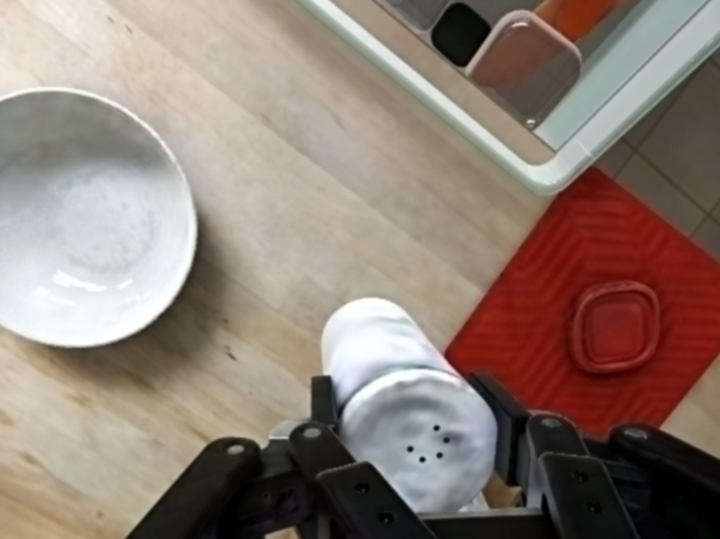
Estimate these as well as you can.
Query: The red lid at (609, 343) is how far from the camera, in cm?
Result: 34.1 cm, roughly.
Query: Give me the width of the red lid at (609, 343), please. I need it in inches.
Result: It measures about 2.7 in.
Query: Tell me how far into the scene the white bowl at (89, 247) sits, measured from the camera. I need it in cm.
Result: Depth: 30.3 cm.
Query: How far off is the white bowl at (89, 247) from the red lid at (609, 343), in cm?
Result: Looks like 37.8 cm.
